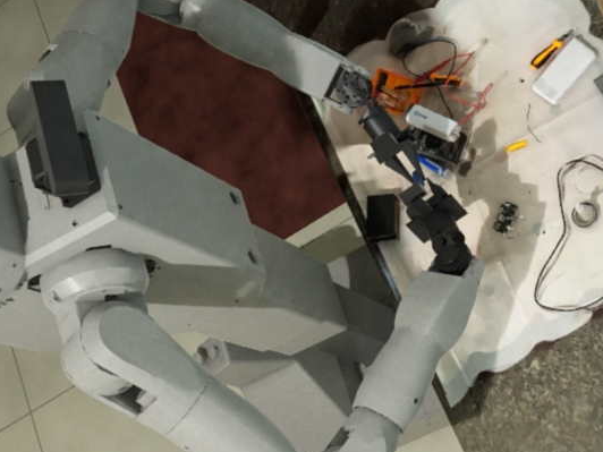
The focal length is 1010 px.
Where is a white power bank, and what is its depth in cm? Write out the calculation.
Pixel: (552, 86)
Edge pixels: (543, 97), (587, 46)
Apparent size = √((587 − 543)² + (97 − 46)²) = 67 px
Real size ≈ 13.4 cm
Depth = focal length × real size / apparent size = 1010 × 13.4 / 67 = 202.0 cm
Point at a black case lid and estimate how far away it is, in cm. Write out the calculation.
Pixel: (385, 218)
Edge pixels: (380, 194), (380, 236)
Apparent size = 236 − 194 = 42 px
Real size ≈ 9.0 cm
Depth = focal length × real size / apparent size = 1010 × 9.0 / 42 = 216.4 cm
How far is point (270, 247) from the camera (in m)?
2.003
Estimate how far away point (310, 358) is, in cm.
246.2
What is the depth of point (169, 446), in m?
3.040
